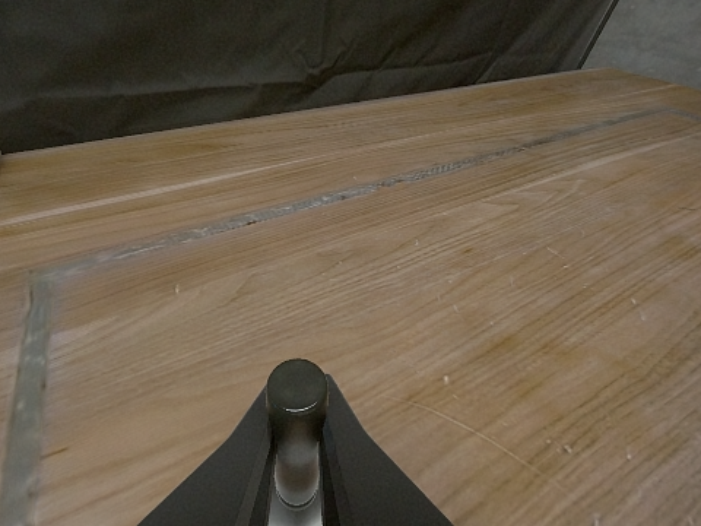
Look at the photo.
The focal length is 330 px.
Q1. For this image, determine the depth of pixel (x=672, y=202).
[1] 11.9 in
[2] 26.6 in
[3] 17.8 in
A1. 3

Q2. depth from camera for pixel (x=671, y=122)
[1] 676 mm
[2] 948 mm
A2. 1

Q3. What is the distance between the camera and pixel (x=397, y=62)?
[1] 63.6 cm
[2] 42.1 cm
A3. 1

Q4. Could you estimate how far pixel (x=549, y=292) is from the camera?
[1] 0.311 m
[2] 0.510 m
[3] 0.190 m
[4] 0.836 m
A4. 1

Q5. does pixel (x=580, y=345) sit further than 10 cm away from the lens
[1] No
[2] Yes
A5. 2

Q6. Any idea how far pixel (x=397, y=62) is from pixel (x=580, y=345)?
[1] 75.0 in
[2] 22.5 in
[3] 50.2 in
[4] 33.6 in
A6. 2

